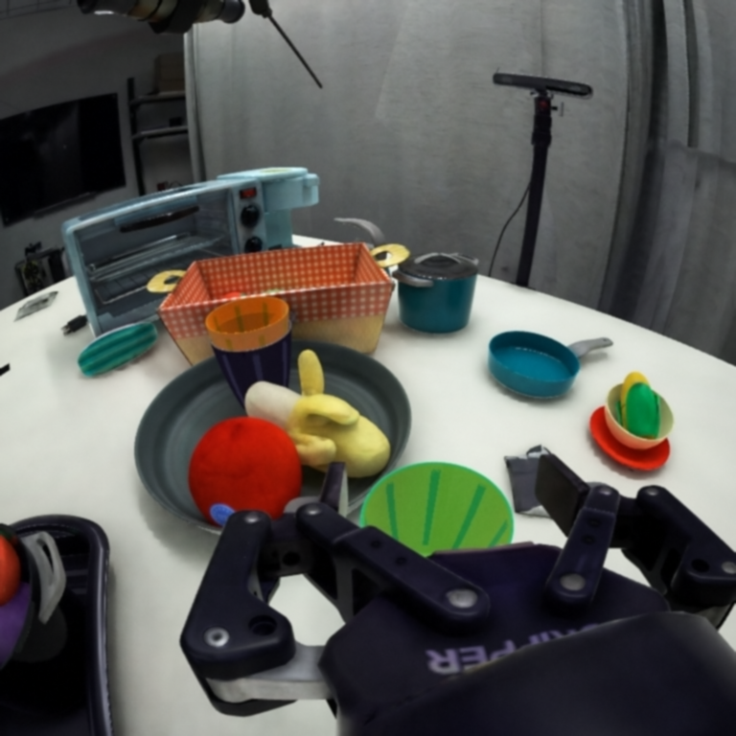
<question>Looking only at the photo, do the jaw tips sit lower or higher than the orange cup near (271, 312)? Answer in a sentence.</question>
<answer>In the photo, the jaw tips appear lower than the orange cup near (271, 312).</answer>
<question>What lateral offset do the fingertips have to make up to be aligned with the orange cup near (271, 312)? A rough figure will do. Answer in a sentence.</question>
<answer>The lateral move that lines the hand up with the orange cup near (271, 312) is 13cm left.</answer>
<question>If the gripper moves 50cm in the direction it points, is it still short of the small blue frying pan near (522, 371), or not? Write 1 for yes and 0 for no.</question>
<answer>0</answer>
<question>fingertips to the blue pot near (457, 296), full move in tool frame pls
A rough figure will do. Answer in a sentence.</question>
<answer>I can touch the blue pot near (457, 296) with my fingertips by moving 8cm right, 8cm up and 32cm forward.</answer>
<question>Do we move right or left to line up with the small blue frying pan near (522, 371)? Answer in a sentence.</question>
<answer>To center on the small blue frying pan near (522, 371), the arm must translate right.</answer>
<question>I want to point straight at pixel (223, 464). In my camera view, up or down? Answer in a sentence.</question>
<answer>Going by the hand-eye camera, the hand must shift toward pixel (223, 464) down.</answer>
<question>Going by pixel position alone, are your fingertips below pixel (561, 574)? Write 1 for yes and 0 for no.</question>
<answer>0.</answer>
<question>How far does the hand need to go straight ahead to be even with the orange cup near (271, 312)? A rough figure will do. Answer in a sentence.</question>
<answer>Looking down the gripper's axis, the fingertips are behind the orange cup near (271, 312) by 21cm.</answer>
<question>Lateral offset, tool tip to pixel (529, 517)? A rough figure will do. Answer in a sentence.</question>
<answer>The off-center distance of pixel (529, 517) from the gripper centerline is 9cm right.</answer>
